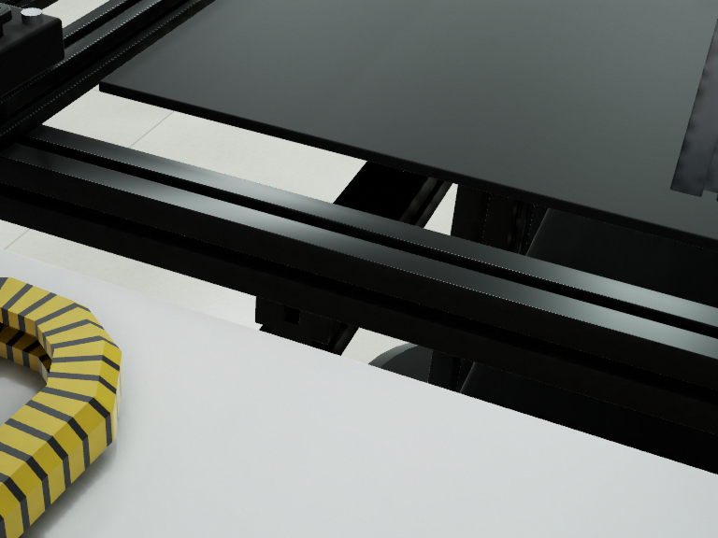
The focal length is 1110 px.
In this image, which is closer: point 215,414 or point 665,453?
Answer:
point 215,414
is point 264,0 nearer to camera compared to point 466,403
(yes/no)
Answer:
no
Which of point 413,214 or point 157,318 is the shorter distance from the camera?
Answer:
point 157,318
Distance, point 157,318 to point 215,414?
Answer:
3.3 centimeters
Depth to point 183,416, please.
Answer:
21.6 centimeters
